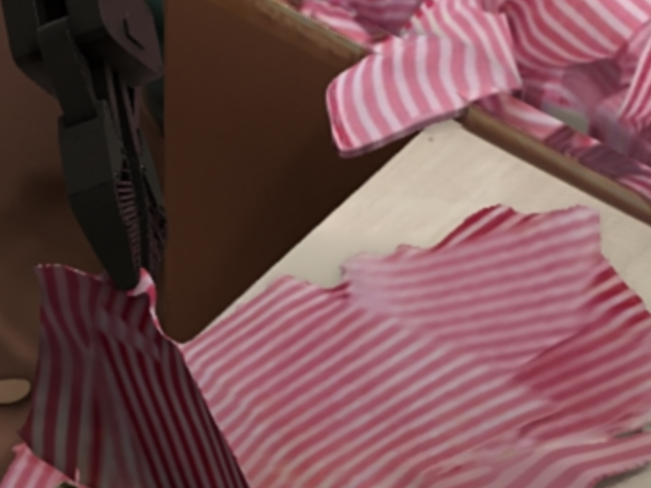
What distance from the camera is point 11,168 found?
11.306 ft

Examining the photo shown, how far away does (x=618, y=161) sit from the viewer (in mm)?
2384

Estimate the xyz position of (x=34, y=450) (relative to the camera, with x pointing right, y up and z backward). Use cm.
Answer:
(-16.7, -11.8, -192.0)

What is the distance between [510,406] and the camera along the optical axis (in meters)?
2.219

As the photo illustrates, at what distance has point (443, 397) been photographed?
2.222 meters

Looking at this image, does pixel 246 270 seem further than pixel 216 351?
Yes

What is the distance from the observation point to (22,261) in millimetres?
3352

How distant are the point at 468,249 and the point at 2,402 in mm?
982

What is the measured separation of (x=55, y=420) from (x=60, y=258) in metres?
1.491

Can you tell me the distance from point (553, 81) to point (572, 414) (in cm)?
31.3

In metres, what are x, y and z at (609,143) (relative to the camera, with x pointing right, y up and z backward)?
(0.204, 0.072, -2.429)

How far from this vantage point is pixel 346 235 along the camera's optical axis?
92.38 inches

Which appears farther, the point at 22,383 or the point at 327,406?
the point at 22,383

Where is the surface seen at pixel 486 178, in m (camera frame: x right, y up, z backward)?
(0.114, 0.046, -2.389)

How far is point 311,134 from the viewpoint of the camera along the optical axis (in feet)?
8.421

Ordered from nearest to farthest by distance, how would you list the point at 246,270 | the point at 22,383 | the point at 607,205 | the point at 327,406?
the point at 327,406, the point at 607,205, the point at 246,270, the point at 22,383

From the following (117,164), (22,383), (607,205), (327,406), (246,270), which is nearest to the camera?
(117,164)

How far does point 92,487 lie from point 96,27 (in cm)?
30.9

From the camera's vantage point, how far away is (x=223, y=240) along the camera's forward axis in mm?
2723

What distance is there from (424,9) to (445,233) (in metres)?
0.205

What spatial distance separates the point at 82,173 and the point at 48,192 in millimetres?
1711

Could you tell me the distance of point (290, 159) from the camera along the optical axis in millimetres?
2602

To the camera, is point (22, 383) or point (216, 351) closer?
point (216, 351)
